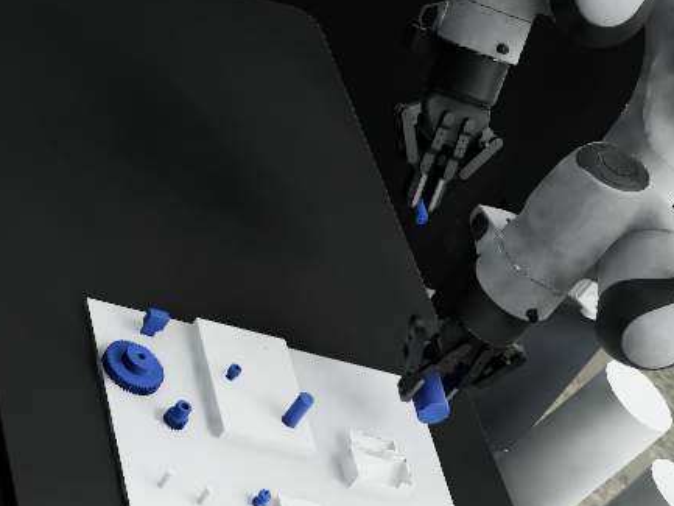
The z-distance from the camera to the thick blue cylinder at (433, 394) is 7.7 ft.
The thick blue cylinder at (433, 394) and the point at (98, 186) sit about 1.4 ft from each other.
The blue round gear at (133, 365) is at a depth of 7.3 ft.
The point at (565, 276) appears at a camera distance of 7.3 ft.
The camera depth at the point at (179, 220) is 8.1 ft.
The Euclidean distance from the blue round gear at (133, 365) to the point at (565, 276) measures 1.4 ft.
